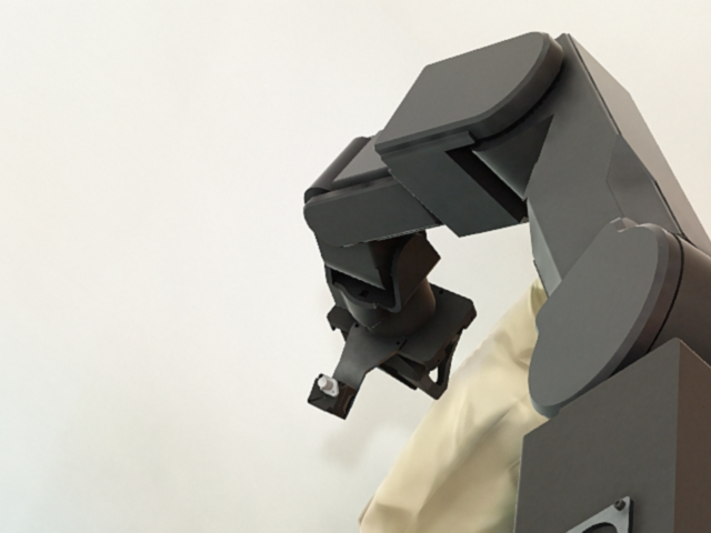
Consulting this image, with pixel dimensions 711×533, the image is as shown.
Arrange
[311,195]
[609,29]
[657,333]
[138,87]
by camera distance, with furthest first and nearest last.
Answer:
[609,29]
[138,87]
[311,195]
[657,333]

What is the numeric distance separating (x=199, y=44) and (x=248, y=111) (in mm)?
78

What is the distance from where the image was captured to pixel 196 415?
2.54 metres

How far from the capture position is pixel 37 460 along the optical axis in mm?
2388

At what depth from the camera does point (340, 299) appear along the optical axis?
2223mm

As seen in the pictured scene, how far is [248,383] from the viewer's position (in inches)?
102.36

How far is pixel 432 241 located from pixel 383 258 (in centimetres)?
71.7

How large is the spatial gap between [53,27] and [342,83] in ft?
1.20

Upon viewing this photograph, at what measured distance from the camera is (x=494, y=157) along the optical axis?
189.3 centimetres

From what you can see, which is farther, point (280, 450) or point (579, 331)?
point (280, 450)

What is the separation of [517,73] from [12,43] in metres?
0.79

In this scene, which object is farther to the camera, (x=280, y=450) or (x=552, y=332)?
(x=280, y=450)

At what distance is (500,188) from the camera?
1956 mm

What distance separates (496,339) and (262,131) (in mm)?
374

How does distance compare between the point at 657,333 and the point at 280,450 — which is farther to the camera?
the point at 280,450

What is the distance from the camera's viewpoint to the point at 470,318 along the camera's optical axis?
223.2 cm

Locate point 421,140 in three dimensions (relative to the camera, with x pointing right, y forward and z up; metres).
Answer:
(0.044, 1.946, 0.084)

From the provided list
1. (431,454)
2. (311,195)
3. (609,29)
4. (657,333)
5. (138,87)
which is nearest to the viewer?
(657,333)

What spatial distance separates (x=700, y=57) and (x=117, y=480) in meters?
0.81

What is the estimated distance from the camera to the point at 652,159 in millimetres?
1787

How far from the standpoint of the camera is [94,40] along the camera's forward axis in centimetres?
263.1

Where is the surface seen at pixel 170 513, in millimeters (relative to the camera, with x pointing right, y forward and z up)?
(-157, 2471, -209)

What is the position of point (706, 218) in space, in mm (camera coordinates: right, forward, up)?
(366, 3055, 51)
